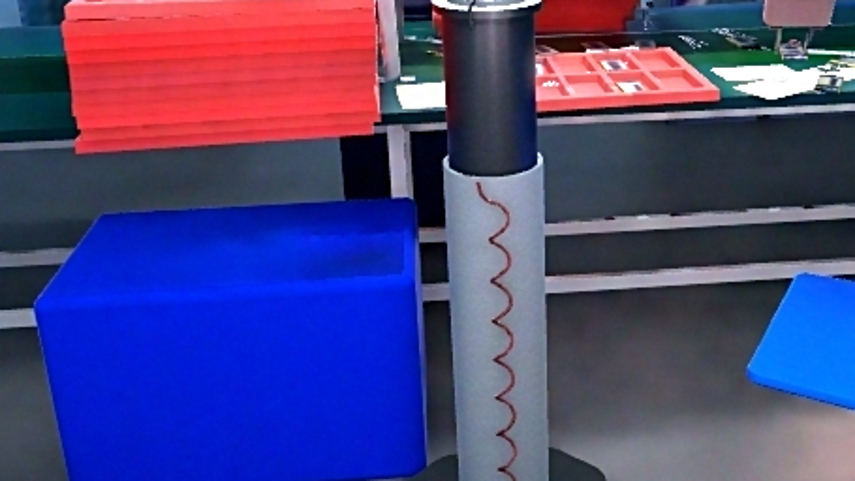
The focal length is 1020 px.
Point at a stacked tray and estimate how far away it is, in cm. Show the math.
Location: (256, 100)
Endpoints: (71, 109), (375, 91)
Span in the image = sqrt((375 - 71)^2 + (109 - 91)^2) = 305 px
Actual span: about 58.5 cm
Depth = focal length * actual span / span in the image = 1020 * 58.5 / 305 = 195.6 cm
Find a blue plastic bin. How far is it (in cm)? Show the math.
Location: (222, 307)
Endpoints: (45, 361), (424, 338)
Span in the image = sqrt((424 - 45)^2 + (361 - 338)^2) = 380 px
Actual span: about 75.1 cm
Depth = focal length * actual span / span in the image = 1020 * 75.1 / 380 = 201.6 cm
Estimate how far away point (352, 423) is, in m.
2.157
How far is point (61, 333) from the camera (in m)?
2.014
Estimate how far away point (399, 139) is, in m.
2.525
